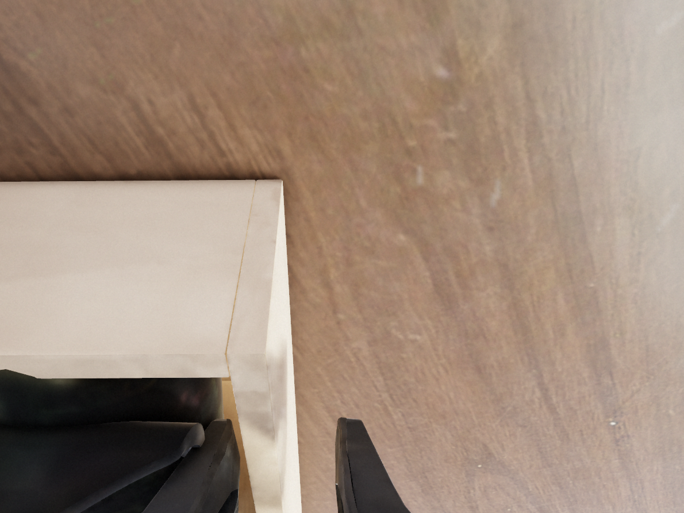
axial distance tip to the spot at (565, 87)	26 millimetres
fingertips → the spot at (311, 241)	50 millimetres
measured fingertip distance to the spot at (615, 485)	185 millimetres
the spot at (565, 87) in-plane end effector correction	right 61 millimetres; up 78 millimetres
